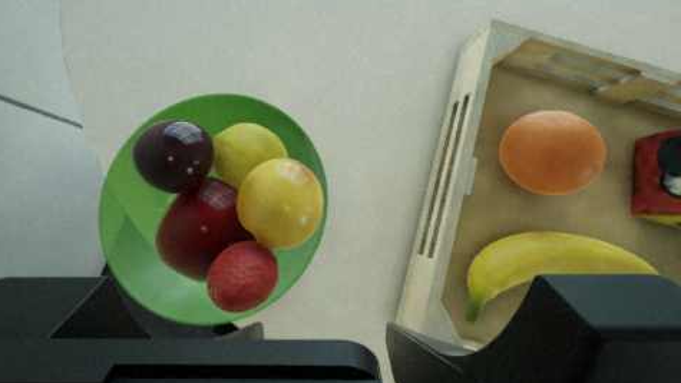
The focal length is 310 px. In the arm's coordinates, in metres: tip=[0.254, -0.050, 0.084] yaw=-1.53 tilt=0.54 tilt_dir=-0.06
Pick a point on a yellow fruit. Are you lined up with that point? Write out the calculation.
Yellow fruit: pixel (281, 207)
Where the gripper would land: (314, 269)
Error right in the picture ≈ -0.023 m
Error up in the picture ≈ 0.056 m
Picture right, in the arm's axes = (cos(yaw), sin(yaw)) = (cos(-1.53), sin(-1.53)) = (0.041, -0.999)
Picture up, in the arm's axes = (-sin(yaw), cos(yaw)) = (0.999, 0.041)
Move = error right × picture right + error up × picture up = -0.023 × (0.041, -0.999) + 0.056 × (0.999, 0.041) = (0.055, 0.025) m
New position = tip + move = (0.254, -0.050) + (0.055, 0.025) = (0.309, -0.025) m
Length of the move = √(0.055² + 0.025²) = 0.060 m
Lined up (within 0.02 m)? 0.060 ≥ 0.02, so no
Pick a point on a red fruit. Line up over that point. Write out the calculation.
Red fruit: pixel (241, 271)
Where the gripper would land: (314, 269)
Error right in the picture ≈ -0.046 m
Error up in the picture ≈ 0.019 m
Picture right, in the arm's axes = (cos(yaw), sin(yaw)) = (cos(-1.53), sin(-1.53)) = (0.041, -0.999)
Picture up, in the arm's axes = (-sin(yaw), cos(yaw)) = (0.999, 0.041)
Move = error right × picture right + error up × picture up = -0.046 × (0.041, -0.999) + 0.019 × (0.999, 0.041) = (0.017, 0.047) m
New position = tip + move = (0.254, -0.050) + (0.017, 0.047) = (0.271, -0.003) m
Length of the move = √(0.017² + 0.047²) = 0.050 m
Lined up to begin with (within 0.02 m)? 0.050 ≥ 0.02, so no
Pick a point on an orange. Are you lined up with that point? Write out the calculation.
Orange: pixel (562, 158)
Where the gripper would land: (314, 269)
Error right in the picture ≈ 0.187 m
Error up in the picture ≈ 0.089 m
Picture right, in the arm's axes = (cos(yaw), sin(yaw)) = (cos(-1.53), sin(-1.53)) = (0.041, -0.999)
Picture up, in the arm's axes = (-sin(yaw), cos(yaw)) = (0.999, 0.041)
Move = error right × picture right + error up × picture up = 0.187 × (0.041, -0.999) + 0.089 × (0.999, 0.041) = (0.097, -0.183) m
New position = tip + move = (0.254, -0.050) + (0.097, -0.183) = (0.351, -0.233) m
Length of the move = √(0.097² + (-0.183)²) = 0.207 m
Lined up (within 0.02 m)? 0.207 ≥ 0.02, so no
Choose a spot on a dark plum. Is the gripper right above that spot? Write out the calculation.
Dark plum: pixel (162, 152)
Where the gripper would land: (314, 269)
Error right in the picture ≈ -0.097 m
Error up in the picture ≈ 0.090 m
Picture right, in the arm's axes = (cos(yaw), sin(yaw)) = (cos(-1.53), sin(-1.53)) = (0.041, -0.999)
Picture up, in the arm's axes = (-sin(yaw), cos(yaw)) = (0.999, 0.041)
Move = error right × picture right + error up × picture up = -0.097 × (0.041, -0.999) + 0.090 × (0.999, 0.041) = (0.086, 0.101) m
New position = tip + move = (0.254, -0.050) + (0.086, 0.101) = (0.340, 0.051) m
Length of the move = √(0.086² + 0.101²) = 0.133 m
Lined up (within 0.02 m)? 0.133 ≥ 0.02, so no
